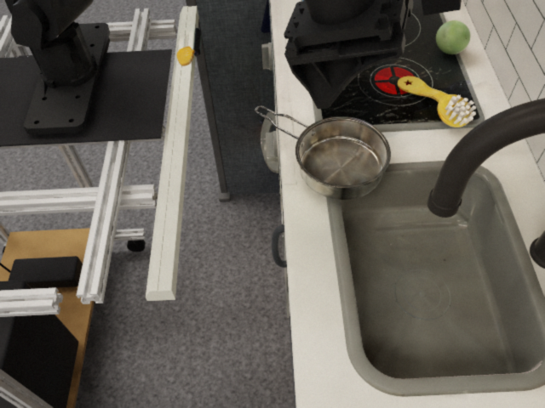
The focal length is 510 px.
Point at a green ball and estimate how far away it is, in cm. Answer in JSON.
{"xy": [450, 33], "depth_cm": 63.4}
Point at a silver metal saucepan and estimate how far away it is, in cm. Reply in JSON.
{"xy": [338, 151], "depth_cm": 56.8}
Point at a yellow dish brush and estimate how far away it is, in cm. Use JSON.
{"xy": [461, 114], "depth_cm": 56.9}
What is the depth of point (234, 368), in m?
1.080
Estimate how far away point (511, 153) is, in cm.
56.7
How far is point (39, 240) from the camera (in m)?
1.181
